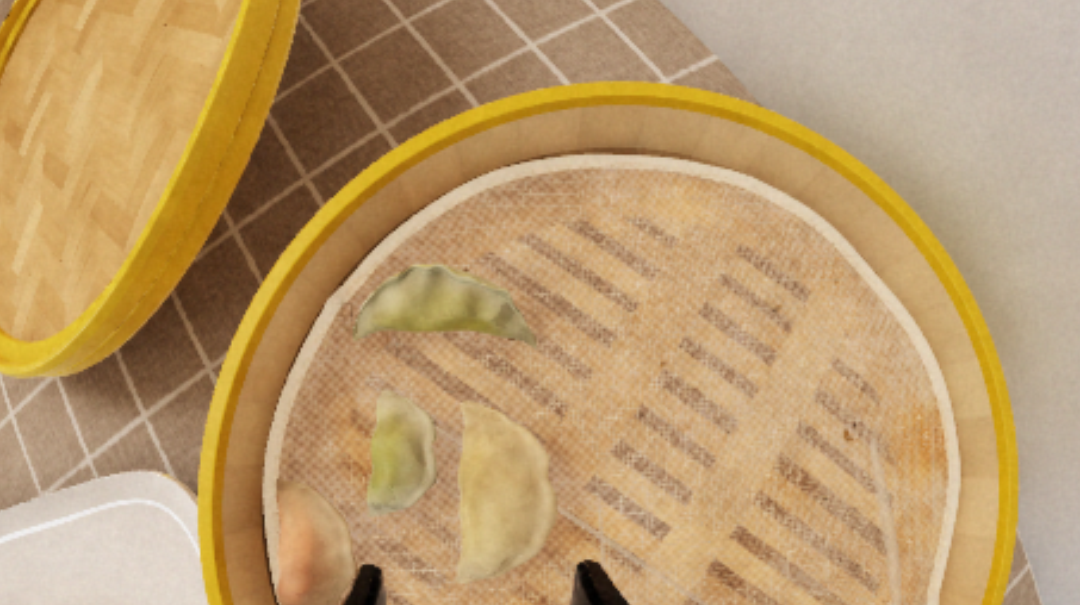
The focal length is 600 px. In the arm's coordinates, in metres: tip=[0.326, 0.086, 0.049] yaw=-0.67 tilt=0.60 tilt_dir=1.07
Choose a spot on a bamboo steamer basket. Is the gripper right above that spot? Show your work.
Bamboo steamer basket: at (783, 167)
Spot straight below the gripper: (490, 559)
Gap right in the image ≈ 0.102 m
Gap up in the image ≈ 0.126 m
Image right, in the arm's axes = (cos(yaw), sin(yaw)) = (cos(-0.67), sin(-0.67)) = (0.784, -0.621)
Image up, in the arm's axes = (-sin(yaw), cos(yaw)) = (0.621, 0.784)
Move = gap right × image right + gap up × image up = 0.102 × (0.784, -0.621) + 0.126 × (0.621, 0.784) = (0.158, 0.035) m
Target = tip + move = (0.326, 0.086) + (0.158, 0.035) = (0.484, 0.121) m
Length of the move = √(0.158² + 0.035²) = 0.162 m
Lined up (within 0.02 m)? 0.162 ≥ 0.02, so no
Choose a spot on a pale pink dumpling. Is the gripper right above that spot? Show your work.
Pale pink dumpling: at (313, 527)
Spot straight below the gripper: (490, 559)
Gap right in the image ≈ -0.055 m
Gap up in the image ≈ 0.008 m
Image right, in the arm's axes = (cos(yaw), sin(yaw)) = (cos(-0.67), sin(-0.67)) = (0.784, -0.621)
Image up, in the arm's axes = (-sin(yaw), cos(yaw)) = (0.621, 0.784)
Move = gap right × image right + gap up × image up = -0.055 × (0.784, -0.621) + 0.008 × (0.621, 0.784) = (-0.038, 0.040) m
Target = tip + move = (0.326, 0.086) + (-0.038, 0.040) = (0.288, 0.126) m
Length of the move = √((-0.038)² + 0.040²) = 0.055 m
Lined up (within 0.02 m)? 0.055 ≥ 0.02, so no
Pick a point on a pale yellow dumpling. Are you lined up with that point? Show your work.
Pale yellow dumpling: at (489, 520)
Spot straight below the gripper: (490, 559)
Gap right in the image ≈ 0.000 m
Gap up in the image ≈ 0.013 m
Image right, in the arm's axes = (cos(yaw), sin(yaw)) = (cos(-0.67), sin(-0.67)) = (0.784, -0.621)
Image up, in the arm's axes = (-sin(yaw), cos(yaw)) = (0.621, 0.784)
Move = gap right × image right + gap up × image up = 0.000 × (0.784, -0.621) + 0.013 × (0.621, 0.784) = (0.008, 0.010) m
Target = tip + move = (0.326, 0.086) + (0.008, 0.010) = (0.334, 0.096) m
Length of the move = √(0.008² + 0.010²) = 0.013 m
Lined up (within 0.02 m)? 0.013 < 0.02, so yes
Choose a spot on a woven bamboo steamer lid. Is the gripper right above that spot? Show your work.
Woven bamboo steamer lid: at (175, 10)
Spot straight below the gripper: (490, 559)
Gap right in the image ≈ -0.121 m
Gap up in the image ≈ 0.200 m
Image right, in the arm's axes = (cos(yaw), sin(yaw)) = (cos(-0.67), sin(-0.67)) = (0.784, -0.621)
Image up, in the arm's axes = (-sin(yaw), cos(yaw)) = (0.621, 0.784)
Move = gap right × image right + gap up × image up = -0.121 × (0.784, -0.621) + 0.200 × (0.621, 0.784) = (0.029, 0.232) m
Target = tip + move = (0.326, 0.086) + (0.029, 0.232) = (0.355, 0.318) m
Length of the move = √(0.029² + 0.232²) = 0.234 m
Lined up (within 0.02 m)? 0.234 ≥ 0.02, so no
